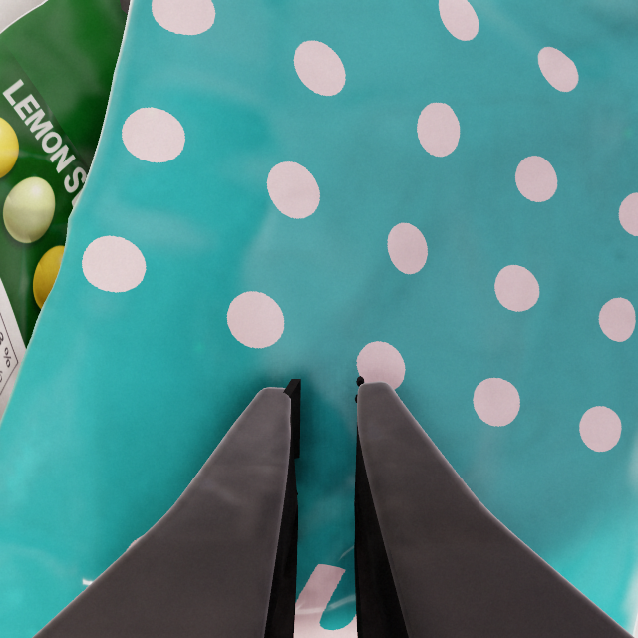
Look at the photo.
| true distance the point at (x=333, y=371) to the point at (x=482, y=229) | 1.4 inches. |
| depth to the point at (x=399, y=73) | 4.2 inches. |
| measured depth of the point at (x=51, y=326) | 3.8 inches. |
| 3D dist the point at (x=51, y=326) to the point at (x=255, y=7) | 2.2 inches. |
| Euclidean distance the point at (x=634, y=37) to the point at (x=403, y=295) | 2.7 inches. |
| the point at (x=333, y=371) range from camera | 4.0 inches. |
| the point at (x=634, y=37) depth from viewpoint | 4.8 inches. |
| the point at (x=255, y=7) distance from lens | 3.9 inches. |
